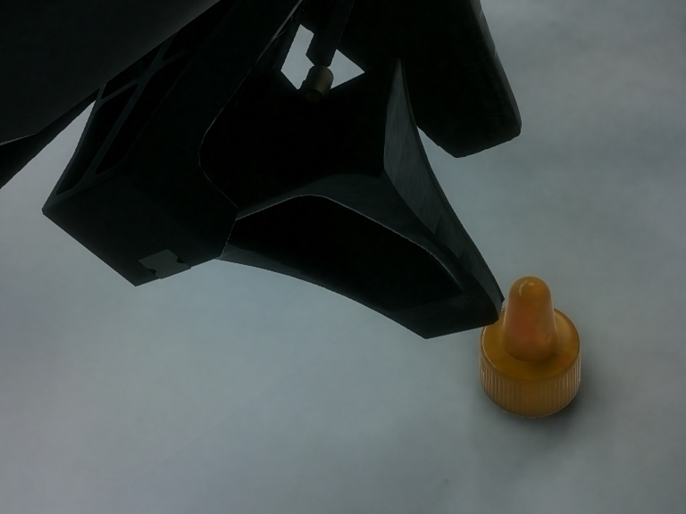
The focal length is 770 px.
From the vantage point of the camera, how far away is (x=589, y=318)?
25.7cm

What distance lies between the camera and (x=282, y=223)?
0.509ft

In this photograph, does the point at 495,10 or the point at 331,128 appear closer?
the point at 331,128

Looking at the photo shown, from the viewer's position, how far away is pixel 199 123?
4.33 inches

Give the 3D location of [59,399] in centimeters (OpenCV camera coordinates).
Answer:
(-10.1, 5.1, 27.3)

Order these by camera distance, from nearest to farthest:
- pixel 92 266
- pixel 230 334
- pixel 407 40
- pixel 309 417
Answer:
pixel 407 40
pixel 309 417
pixel 230 334
pixel 92 266

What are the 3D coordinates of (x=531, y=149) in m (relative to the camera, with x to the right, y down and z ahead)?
(0.077, -0.044, 0.316)

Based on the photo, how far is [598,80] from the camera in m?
0.337

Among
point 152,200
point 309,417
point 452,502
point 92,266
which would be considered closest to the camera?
point 152,200

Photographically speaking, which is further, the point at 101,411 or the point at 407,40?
the point at 101,411

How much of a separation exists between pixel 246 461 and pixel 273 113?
0.147m

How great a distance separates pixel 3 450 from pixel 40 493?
25 millimetres

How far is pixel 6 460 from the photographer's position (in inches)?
10.25

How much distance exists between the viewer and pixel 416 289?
167 millimetres

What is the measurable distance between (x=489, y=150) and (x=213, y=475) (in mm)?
170

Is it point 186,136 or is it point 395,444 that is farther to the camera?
point 395,444

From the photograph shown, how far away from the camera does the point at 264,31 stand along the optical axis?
0.117 metres

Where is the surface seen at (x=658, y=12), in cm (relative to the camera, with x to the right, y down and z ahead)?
(14.8, -11.5, 36.3)

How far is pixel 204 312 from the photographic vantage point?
0.288 m

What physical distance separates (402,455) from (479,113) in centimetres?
10.5

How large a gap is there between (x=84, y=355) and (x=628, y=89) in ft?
0.811

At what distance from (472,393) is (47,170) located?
0.758 feet

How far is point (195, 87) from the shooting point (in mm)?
109
